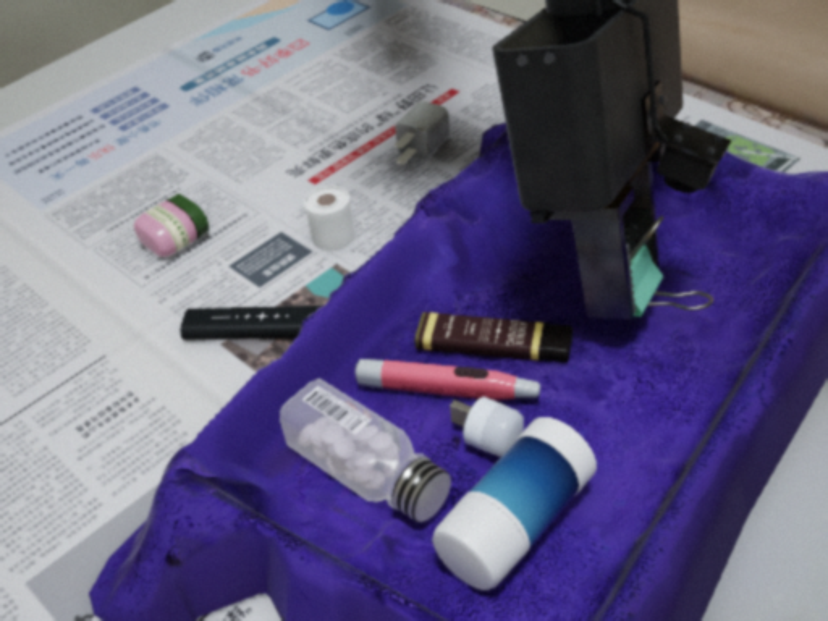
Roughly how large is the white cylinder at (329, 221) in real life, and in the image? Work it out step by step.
True size ≈ 4.0 cm
Edges: (324, 186), (334, 250)
Size in pixels = sqrt((334 - 324)^2 + (250 - 186)^2) = 65 px
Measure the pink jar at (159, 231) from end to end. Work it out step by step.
True size ≈ 3.3 cm
Edges: (143, 243), (187, 214)
Size in pixels = sqrt((187 - 143)^2 + (243 - 214)^2) = 53 px
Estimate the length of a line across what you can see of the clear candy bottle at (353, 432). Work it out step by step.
True size ≈ 3.7 cm
Edges: (327, 472), (369, 409)
Size in pixels = sqrt((369 - 327)^2 + (472 - 409)^2) = 76 px
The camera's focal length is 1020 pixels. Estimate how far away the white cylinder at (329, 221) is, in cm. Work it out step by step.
Distance from the camera = focal length * true size / size in pixels = 1020 * 4.0 / 65 = 62.8 cm
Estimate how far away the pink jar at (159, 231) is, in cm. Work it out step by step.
Distance from the camera = focal length * true size / size in pixels = 1020 * 3.3 / 53 = 63.5 cm
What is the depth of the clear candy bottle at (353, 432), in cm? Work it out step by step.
Distance from the camera = focal length * true size / size in pixels = 1020 * 3.7 / 76 = 49.7 cm
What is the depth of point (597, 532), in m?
0.451
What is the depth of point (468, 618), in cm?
43.1
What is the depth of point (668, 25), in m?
0.503
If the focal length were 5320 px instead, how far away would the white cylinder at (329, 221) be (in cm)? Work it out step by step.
Distance from the camera = focal length * true size / size in pixels = 5320 * 4.0 / 65 = 327.4 cm
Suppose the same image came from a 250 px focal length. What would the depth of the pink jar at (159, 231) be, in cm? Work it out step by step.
Distance from the camera = focal length * true size / size in pixels = 250 * 3.3 / 53 = 15.6 cm
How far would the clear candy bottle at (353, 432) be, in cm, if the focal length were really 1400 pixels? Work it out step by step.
Distance from the camera = focal length * true size / size in pixels = 1400 * 3.7 / 76 = 68.2 cm
